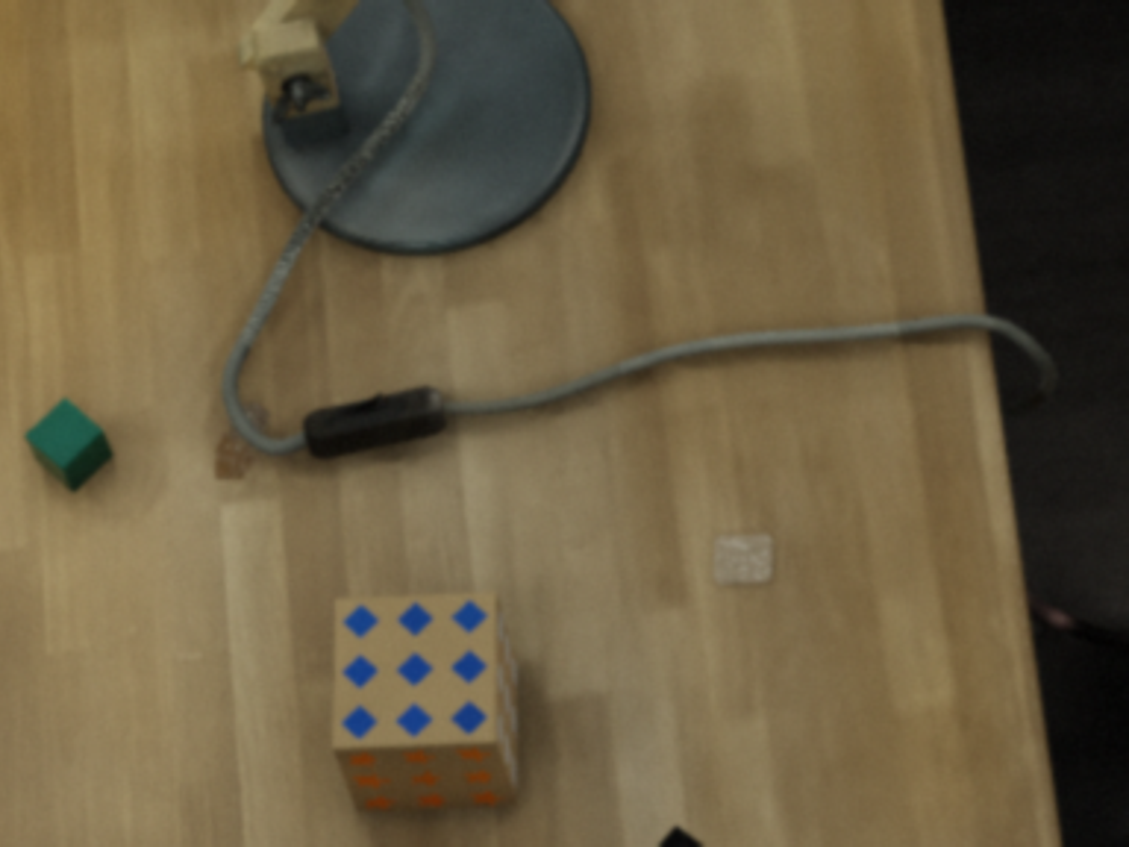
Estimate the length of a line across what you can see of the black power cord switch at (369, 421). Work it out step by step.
Actual size ≈ 6.1 cm
Edge pixels: (306, 436), (443, 405)
Apparent size = √((443 - 306)² + (436 - 405)²) = 140 px
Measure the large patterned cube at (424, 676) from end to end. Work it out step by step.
Actual size ≈ 9.4 cm
Edge pixels: (424, 594), (424, 808)
Apparent size = 808 - 594 = 214 px
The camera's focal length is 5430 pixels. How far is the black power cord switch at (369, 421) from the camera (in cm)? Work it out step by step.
Distance from the camera = focal length × actual size / apparent size = 5430 × 6.1 / 140 = 236.6 cm
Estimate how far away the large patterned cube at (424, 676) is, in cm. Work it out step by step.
Distance from the camera = focal length × actual size / apparent size = 5430 × 9.4 / 214 = 238.5 cm
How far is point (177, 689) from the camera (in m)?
2.35
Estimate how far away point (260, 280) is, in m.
2.44
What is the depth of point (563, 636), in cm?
233.6
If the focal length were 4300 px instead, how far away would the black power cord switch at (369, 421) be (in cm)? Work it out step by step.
Distance from the camera = focal length × actual size / apparent size = 4300 × 6.1 / 140 = 187.4 cm
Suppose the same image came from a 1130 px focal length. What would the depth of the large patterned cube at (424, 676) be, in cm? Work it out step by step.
Distance from the camera = focal length × actual size / apparent size = 1130 × 9.4 / 214 = 49.6 cm
